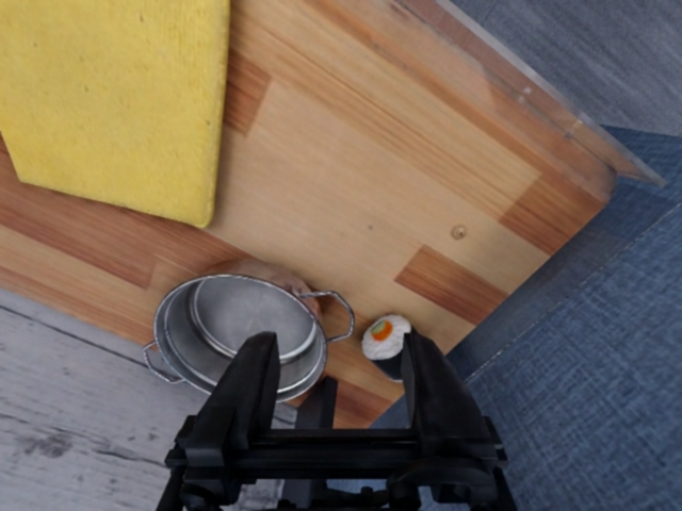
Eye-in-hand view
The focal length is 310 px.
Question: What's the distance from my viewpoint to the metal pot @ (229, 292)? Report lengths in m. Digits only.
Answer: 0.197

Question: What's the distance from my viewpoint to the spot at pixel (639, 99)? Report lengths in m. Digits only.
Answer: 0.656

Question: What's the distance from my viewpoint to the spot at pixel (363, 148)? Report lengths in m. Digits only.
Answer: 0.154

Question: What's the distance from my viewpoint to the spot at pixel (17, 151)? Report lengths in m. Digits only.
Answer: 0.153

